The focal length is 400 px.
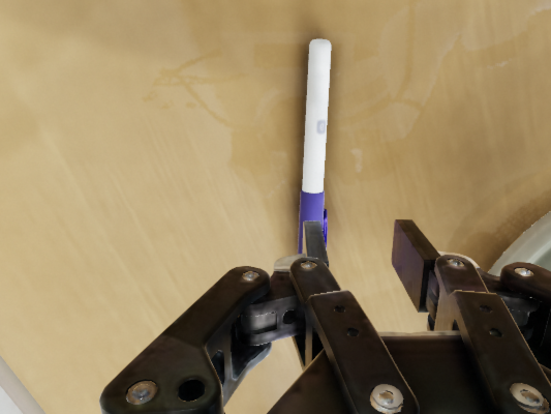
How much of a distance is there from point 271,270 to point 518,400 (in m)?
0.175

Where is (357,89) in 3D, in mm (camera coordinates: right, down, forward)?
(42, -60, 203)

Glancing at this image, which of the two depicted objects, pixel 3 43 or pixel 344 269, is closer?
pixel 3 43

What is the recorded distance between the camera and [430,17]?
19.2 centimetres

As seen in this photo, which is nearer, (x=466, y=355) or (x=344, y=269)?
(x=466, y=355)

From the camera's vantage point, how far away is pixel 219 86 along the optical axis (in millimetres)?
202

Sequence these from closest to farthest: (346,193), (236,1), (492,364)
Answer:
(492,364) < (236,1) < (346,193)

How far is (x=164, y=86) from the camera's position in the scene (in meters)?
0.202

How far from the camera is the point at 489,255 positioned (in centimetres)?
23.8

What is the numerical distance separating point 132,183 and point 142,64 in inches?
2.45

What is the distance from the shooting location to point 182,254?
0.234 meters

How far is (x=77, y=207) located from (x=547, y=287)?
219 millimetres

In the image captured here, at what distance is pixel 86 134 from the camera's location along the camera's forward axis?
209 mm

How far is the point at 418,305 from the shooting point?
14.0 cm

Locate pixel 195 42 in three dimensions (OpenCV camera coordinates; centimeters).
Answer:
(-3.9, -8.0, 19.5)

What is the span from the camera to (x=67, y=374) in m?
0.263

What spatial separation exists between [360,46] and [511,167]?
10.9cm
